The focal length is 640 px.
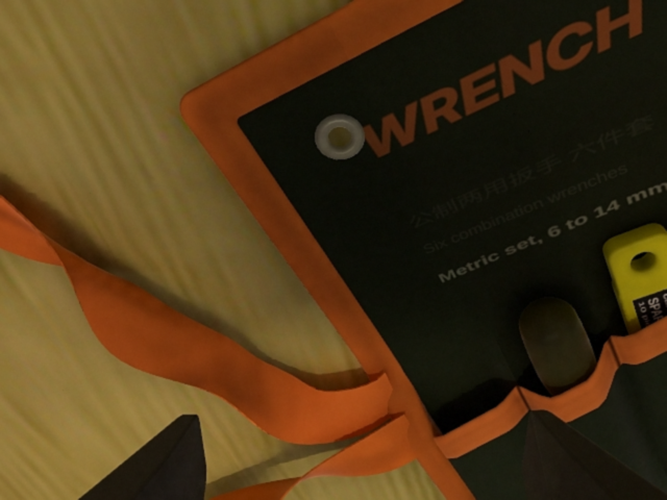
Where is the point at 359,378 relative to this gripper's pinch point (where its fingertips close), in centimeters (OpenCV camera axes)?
(0.2, 0.6, 8.3)

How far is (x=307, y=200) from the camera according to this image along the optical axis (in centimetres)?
15.6

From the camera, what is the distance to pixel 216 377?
0.171 m

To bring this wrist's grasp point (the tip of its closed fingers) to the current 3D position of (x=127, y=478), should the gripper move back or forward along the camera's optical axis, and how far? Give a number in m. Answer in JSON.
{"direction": "back", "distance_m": 0.028}

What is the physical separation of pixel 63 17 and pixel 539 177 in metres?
0.110

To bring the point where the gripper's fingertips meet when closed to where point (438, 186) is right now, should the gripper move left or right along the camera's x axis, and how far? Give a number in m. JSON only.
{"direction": "right", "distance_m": 0.020}

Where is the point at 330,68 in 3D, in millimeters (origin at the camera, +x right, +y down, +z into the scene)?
(-1, -38, 135)

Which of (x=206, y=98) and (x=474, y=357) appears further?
(x=474, y=357)

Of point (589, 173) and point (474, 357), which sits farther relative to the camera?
point (474, 357)

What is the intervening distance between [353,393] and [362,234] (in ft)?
0.168

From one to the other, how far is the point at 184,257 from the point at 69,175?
0.034 metres

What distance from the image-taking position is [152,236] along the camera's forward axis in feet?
0.539

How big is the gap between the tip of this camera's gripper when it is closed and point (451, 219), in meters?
0.066

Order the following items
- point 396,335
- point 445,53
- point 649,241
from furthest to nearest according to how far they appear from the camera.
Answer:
point 396,335, point 649,241, point 445,53

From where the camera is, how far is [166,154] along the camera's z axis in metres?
0.150

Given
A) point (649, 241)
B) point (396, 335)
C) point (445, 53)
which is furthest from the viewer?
point (396, 335)

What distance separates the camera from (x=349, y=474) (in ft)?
0.661

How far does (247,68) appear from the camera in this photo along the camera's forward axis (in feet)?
0.445

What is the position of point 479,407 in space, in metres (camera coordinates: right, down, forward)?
(0.045, 0.049, 0.200)

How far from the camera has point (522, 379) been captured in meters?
0.184

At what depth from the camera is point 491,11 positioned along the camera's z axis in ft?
0.424

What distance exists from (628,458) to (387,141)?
118mm

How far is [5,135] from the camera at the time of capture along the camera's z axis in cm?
14.8

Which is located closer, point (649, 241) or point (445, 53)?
point (445, 53)

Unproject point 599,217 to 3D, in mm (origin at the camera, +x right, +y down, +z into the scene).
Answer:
(65, -8, 158)

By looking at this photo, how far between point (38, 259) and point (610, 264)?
14.4 centimetres

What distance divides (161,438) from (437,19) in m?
0.094
